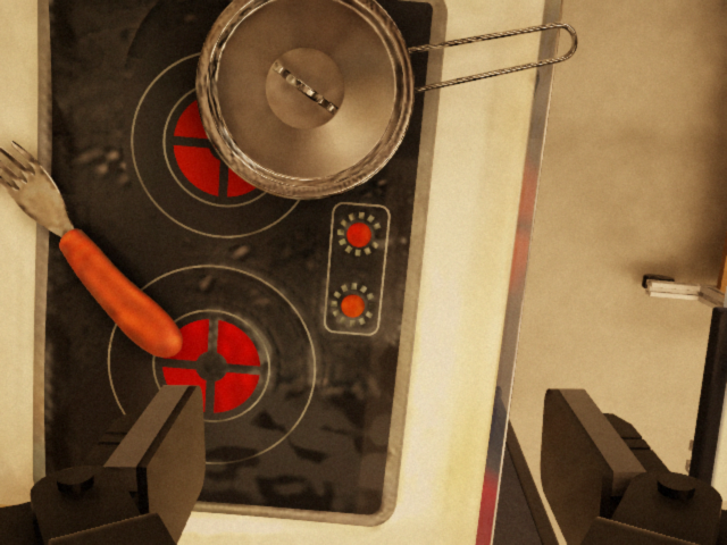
the point at [683, 150] observed depth (cm)	104.9
nearer the camera, the point at [626, 24] or the fork at [140, 320]	fork at [140, 320]
the silver lid at [325, 85] distance to camera (cm)	33.8
